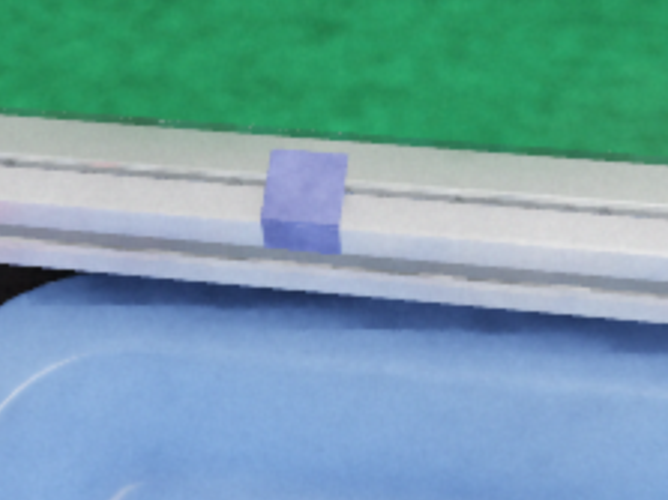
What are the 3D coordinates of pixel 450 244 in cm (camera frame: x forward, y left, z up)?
(17.1, -1.5, 0.1)

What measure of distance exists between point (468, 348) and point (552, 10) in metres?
0.05

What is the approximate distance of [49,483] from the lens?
0.672ft

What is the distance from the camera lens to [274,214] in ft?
0.56

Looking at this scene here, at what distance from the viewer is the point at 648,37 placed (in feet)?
0.59

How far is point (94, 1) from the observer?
7.32 inches

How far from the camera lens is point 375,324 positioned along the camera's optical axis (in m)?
0.20

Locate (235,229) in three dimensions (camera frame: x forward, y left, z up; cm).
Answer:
(17.5, 1.3, 0.3)

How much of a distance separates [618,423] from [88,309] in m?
0.08

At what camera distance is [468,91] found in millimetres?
176

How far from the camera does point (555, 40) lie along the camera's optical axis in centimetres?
18.0

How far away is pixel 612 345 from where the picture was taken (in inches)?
7.71

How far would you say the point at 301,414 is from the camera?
20.4 cm

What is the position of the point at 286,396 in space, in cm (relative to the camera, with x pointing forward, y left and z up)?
(20.1, 0.7, -2.3)
